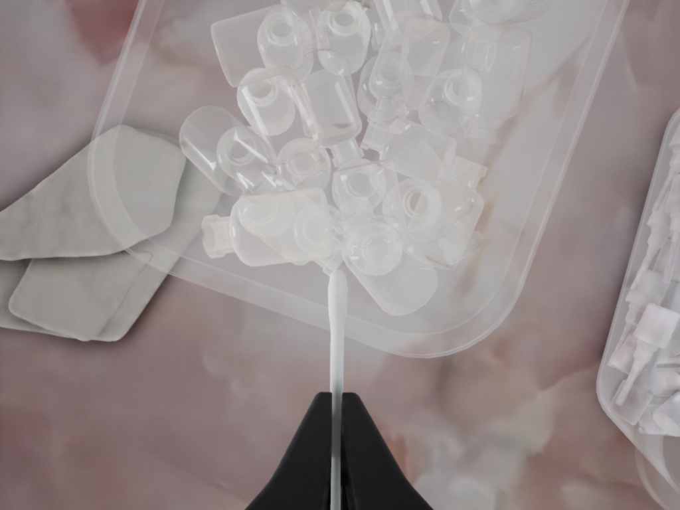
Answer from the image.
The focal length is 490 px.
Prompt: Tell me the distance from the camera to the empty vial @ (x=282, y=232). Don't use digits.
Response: Five inches.

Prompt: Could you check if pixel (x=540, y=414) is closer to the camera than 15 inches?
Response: Yes.

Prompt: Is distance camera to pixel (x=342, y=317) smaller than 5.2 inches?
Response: Yes.

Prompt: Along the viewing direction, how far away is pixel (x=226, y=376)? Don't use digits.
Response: Eight inches.

